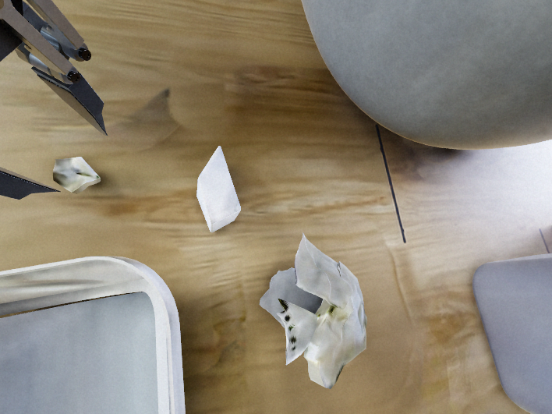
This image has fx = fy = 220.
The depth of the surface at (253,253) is 28.2 cm.
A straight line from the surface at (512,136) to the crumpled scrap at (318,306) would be 32.6 cm long.
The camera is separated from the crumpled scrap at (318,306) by 21.1 cm.
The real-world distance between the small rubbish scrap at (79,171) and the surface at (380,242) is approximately 38.4 cm.
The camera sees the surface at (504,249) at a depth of 37.7 cm.
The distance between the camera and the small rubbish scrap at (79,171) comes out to 24.1 cm.
